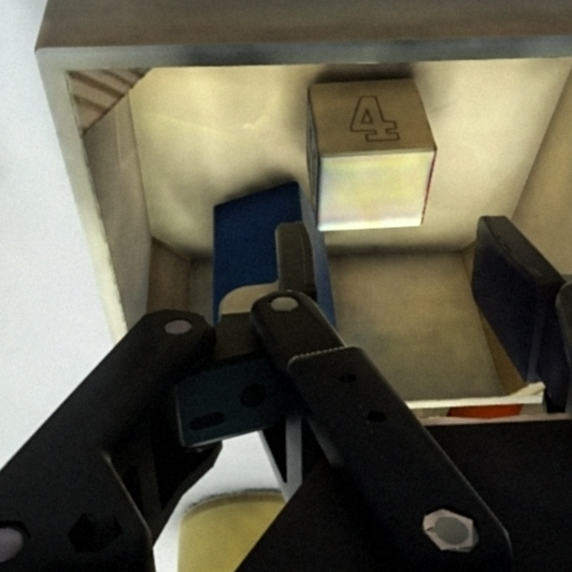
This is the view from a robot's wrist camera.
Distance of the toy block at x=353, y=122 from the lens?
0.181 meters

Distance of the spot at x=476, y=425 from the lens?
0.102 meters

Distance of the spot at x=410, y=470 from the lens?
0.083 meters

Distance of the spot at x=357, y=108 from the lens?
0.184 meters

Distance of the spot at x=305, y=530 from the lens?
0.085 meters

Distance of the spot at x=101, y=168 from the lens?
0.148 meters

